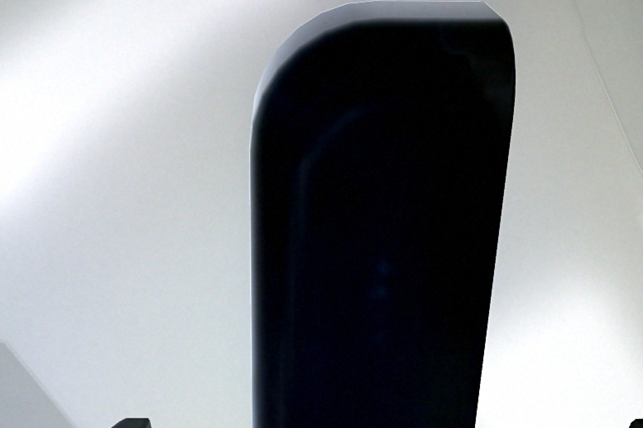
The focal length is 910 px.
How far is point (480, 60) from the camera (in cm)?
10.1
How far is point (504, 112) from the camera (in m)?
0.102
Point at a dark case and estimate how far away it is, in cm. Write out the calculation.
Pixel: (366, 207)
Edges: (250, 264), (494, 264)
Size in pixels = 494 - 250 = 244 px
Physical size ~ 3.0 cm
Distance from the camera = focal length * physical size / size in pixels = 910 * 3.0 / 244 = 11.2 cm
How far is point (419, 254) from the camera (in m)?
0.110
